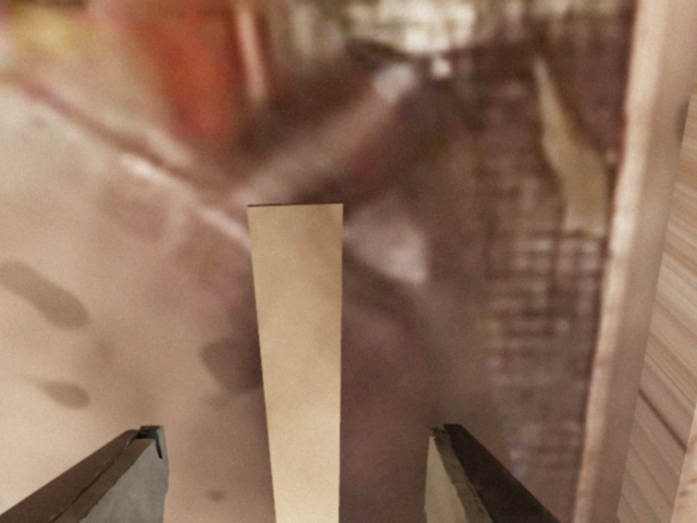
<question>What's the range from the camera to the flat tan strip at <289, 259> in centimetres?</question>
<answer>The depth is 8.4 cm.</answer>
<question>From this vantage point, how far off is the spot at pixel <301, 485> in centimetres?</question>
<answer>I'd estimate 9.8 cm.</answer>
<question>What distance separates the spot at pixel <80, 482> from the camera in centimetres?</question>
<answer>7.4 cm.</answer>
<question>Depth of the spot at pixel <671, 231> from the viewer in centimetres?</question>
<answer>It's 8.5 cm away.</answer>
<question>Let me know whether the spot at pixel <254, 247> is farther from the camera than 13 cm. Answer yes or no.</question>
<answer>No</answer>
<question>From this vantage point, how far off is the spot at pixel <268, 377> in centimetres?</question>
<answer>About 9.1 cm from the camera.</answer>
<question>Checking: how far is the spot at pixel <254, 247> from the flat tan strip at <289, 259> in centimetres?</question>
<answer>I'd say 0.5 cm.</answer>
